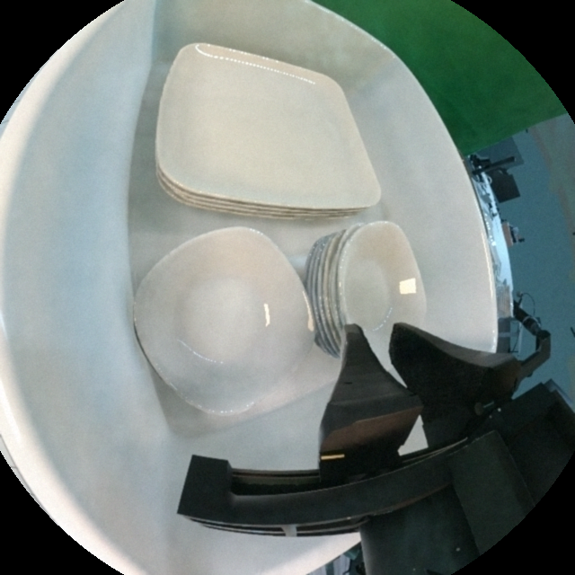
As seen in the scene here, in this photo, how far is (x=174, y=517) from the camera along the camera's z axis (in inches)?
2.48

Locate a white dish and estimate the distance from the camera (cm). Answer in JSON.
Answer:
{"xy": [235, 280], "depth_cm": 18.3}

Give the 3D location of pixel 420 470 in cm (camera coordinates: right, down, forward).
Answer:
(2.5, 3.4, 2.8)

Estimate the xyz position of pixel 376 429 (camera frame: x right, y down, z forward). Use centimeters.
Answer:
(2.0, 3.2, 4.2)

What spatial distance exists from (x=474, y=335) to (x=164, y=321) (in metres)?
0.35

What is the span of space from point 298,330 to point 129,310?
131 millimetres

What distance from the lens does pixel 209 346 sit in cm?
16.8

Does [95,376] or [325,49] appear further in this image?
[325,49]

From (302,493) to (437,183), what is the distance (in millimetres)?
342

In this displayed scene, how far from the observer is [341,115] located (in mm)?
245

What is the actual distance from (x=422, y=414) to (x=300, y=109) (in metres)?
0.31

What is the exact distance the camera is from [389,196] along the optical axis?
0.31 meters

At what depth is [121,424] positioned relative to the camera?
6.9 cm

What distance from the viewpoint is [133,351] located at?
119mm

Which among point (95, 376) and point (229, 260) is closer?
point (95, 376)

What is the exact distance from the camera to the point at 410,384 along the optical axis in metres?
0.10

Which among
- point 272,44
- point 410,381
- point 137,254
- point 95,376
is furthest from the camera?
point 272,44

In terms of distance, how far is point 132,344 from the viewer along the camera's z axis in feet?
0.40
